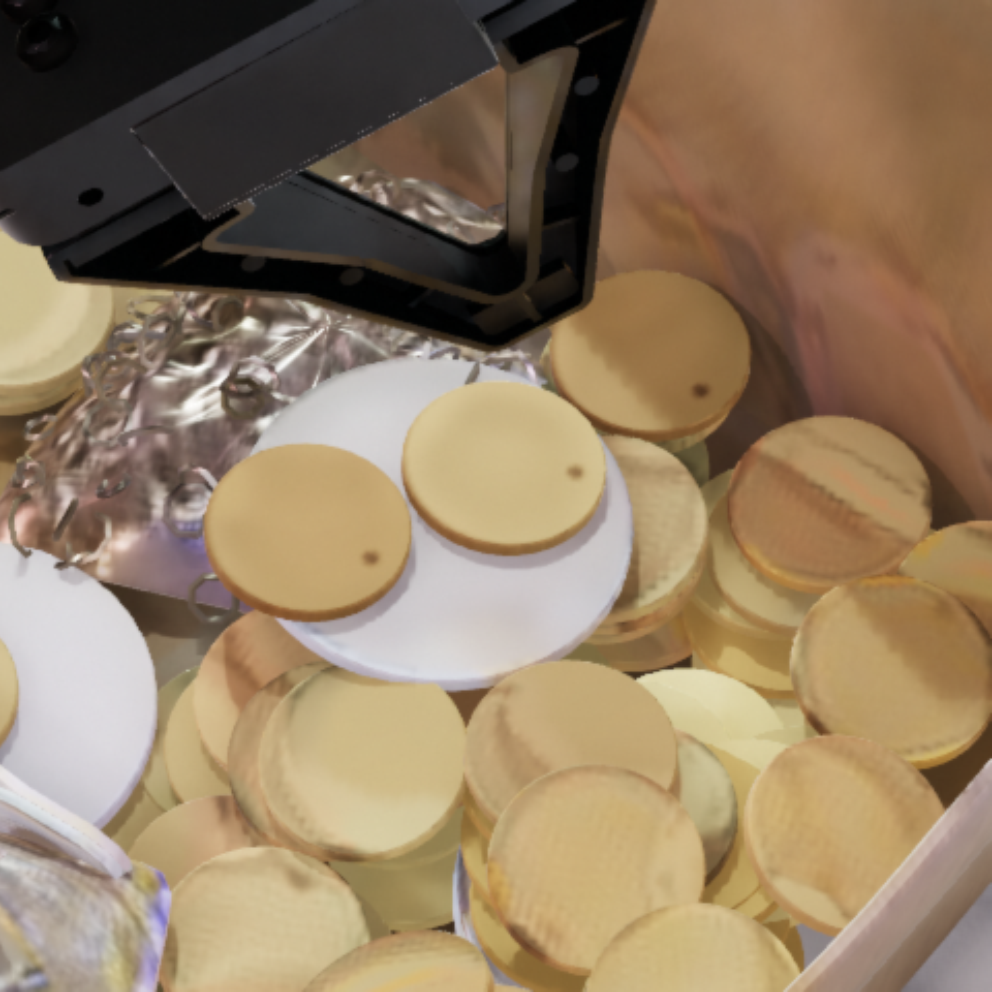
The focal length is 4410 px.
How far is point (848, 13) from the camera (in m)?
0.56
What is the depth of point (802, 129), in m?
0.57
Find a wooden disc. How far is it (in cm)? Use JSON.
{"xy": [484, 501], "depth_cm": 57.0}
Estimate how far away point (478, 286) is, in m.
0.48
